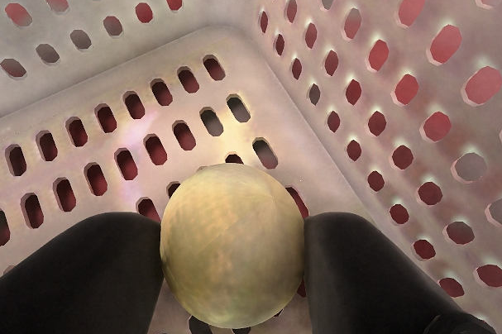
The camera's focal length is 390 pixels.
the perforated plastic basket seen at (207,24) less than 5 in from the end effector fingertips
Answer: yes
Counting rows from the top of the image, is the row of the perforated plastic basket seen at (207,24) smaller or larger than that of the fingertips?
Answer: smaller
